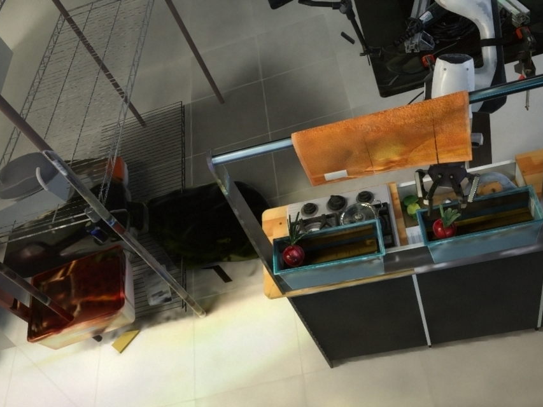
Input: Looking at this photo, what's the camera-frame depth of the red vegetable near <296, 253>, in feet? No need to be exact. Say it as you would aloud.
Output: four feet
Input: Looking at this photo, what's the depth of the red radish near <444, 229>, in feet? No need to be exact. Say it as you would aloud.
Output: four feet
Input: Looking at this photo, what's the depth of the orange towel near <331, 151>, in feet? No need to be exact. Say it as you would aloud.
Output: four feet
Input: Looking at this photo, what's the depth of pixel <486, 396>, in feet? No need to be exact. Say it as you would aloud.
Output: six feet
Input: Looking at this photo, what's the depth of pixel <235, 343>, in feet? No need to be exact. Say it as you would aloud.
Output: seven feet
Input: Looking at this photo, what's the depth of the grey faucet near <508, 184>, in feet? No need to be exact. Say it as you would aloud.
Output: four feet
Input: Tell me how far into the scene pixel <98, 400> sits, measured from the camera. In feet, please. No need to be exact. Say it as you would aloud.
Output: seven feet
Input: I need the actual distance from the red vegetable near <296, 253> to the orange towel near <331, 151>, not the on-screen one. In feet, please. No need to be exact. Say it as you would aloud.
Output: one foot
